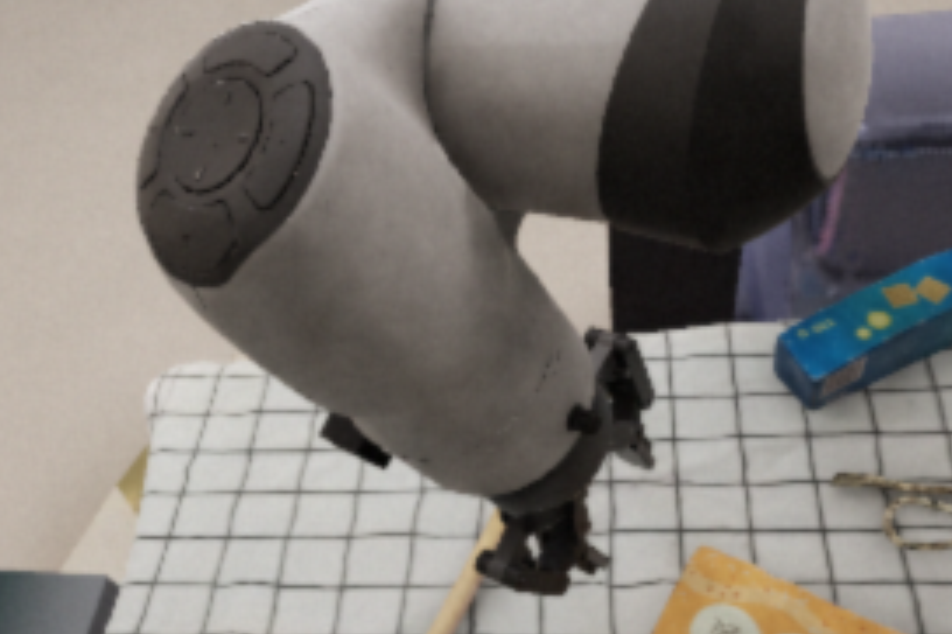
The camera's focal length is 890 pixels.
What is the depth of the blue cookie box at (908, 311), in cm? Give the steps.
Real span: about 6.7 cm
Edges: (892, 275), (928, 356)
Span in pixels = sqrt((928 - 892)^2 + (356 - 275)^2) = 89 px
Distance = focal length * real span / span in pixels = 890 * 6.7 / 89 = 67.0 cm
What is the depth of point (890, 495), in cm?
61.5
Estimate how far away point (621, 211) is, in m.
0.26
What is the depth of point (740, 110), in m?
0.22
